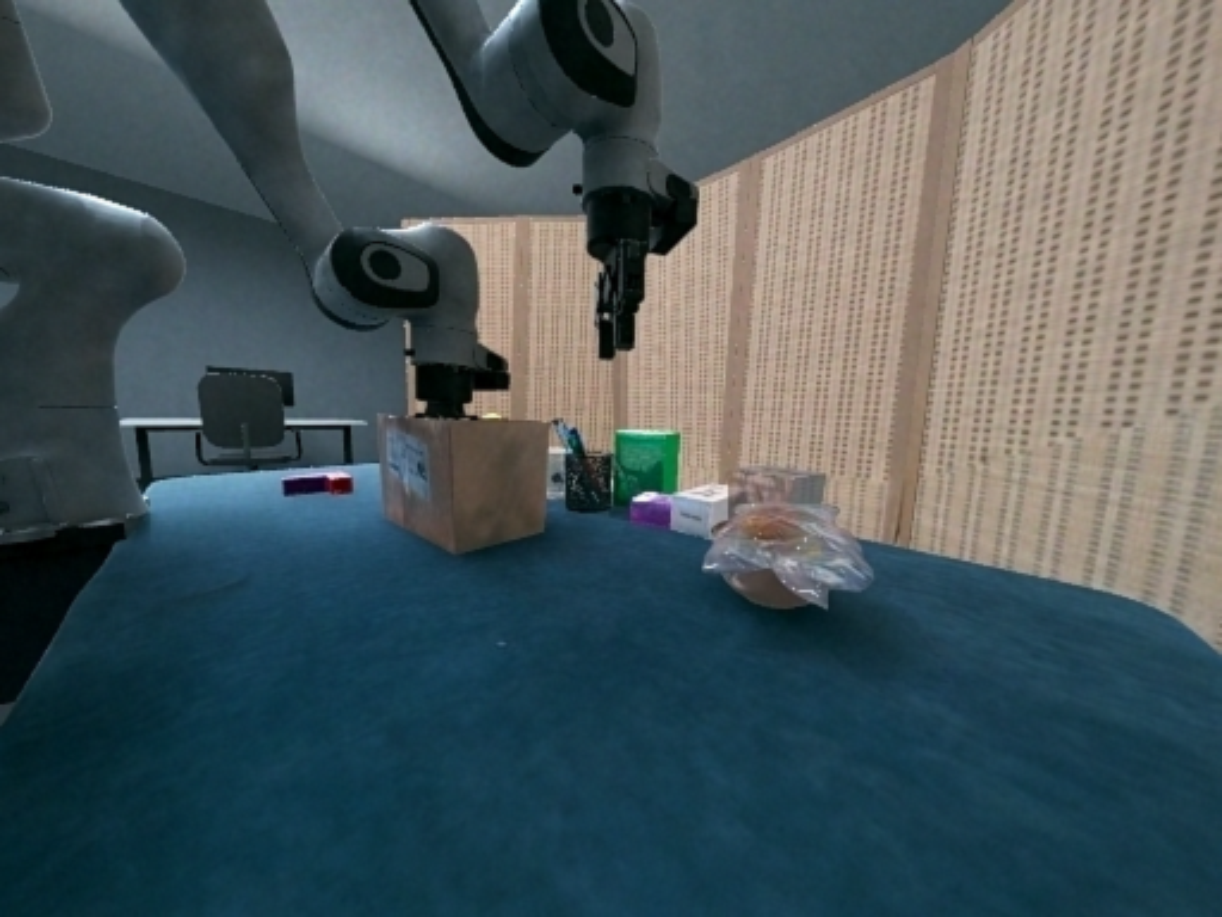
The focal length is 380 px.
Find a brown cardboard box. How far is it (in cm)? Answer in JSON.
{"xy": [476, 483], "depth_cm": 43.6}
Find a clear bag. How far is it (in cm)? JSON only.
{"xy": [817, 557], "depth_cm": 26.7}
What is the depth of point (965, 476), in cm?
80.1
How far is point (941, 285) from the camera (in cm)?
85.0
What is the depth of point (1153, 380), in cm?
55.2
